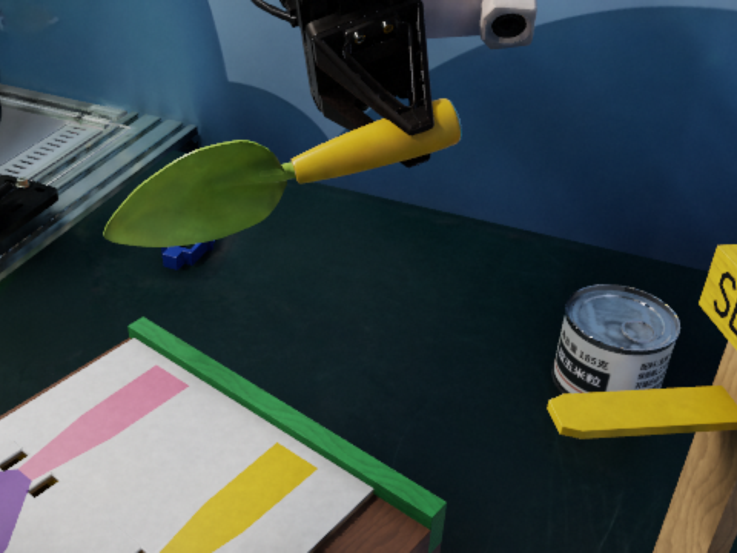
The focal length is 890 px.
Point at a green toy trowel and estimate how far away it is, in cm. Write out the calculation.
Location: (194, 195)
Edges: (102, 233), (451, 102)
Apparent size = sqrt((451 - 102)^2 + (233 - 102)^2) = 373 px
Actual size: about 20.5 cm
Distance = focal length * actual size / apparent size = 890 * 20.5 / 373 = 48.9 cm
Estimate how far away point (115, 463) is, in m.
0.450
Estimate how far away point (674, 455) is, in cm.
57.0
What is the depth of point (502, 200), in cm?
86.0
